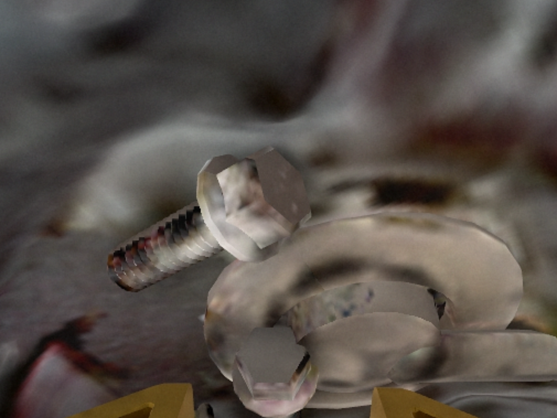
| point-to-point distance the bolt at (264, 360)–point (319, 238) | 21mm |
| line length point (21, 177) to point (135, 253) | 17mm |
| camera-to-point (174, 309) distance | 98mm |
